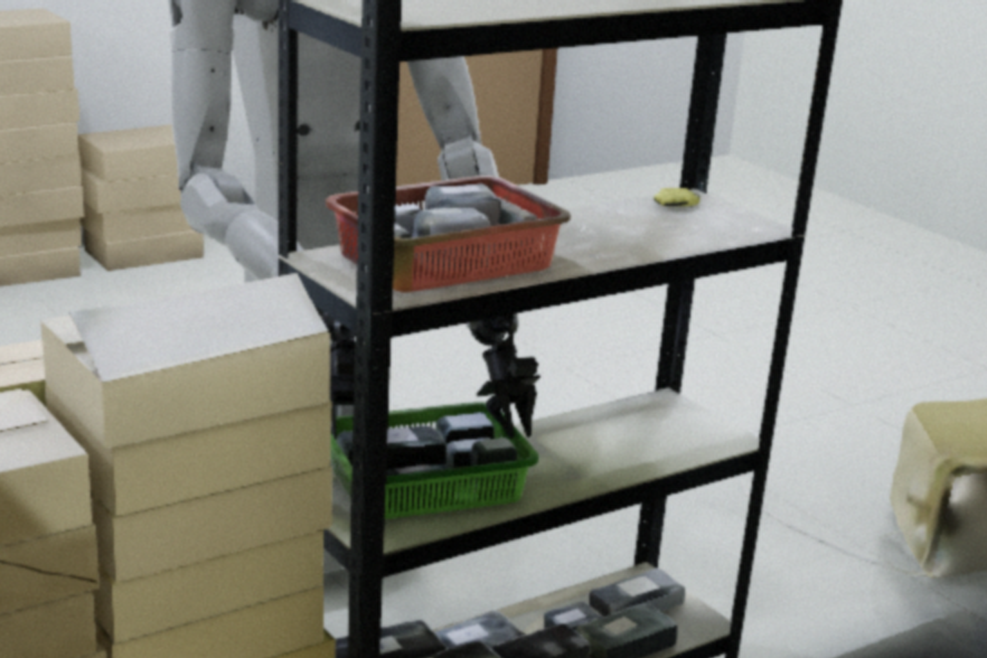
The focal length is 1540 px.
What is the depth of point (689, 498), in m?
3.958
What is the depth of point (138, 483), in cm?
220.2
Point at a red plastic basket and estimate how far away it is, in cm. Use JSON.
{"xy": [510, 192], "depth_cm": 260.5}
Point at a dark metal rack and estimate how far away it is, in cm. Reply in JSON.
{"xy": [629, 472], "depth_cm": 281.2}
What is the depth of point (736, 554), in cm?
371.2
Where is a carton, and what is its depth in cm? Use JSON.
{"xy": [31, 483], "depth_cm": 210.1}
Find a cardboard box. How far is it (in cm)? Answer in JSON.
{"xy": [244, 346], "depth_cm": 221.2}
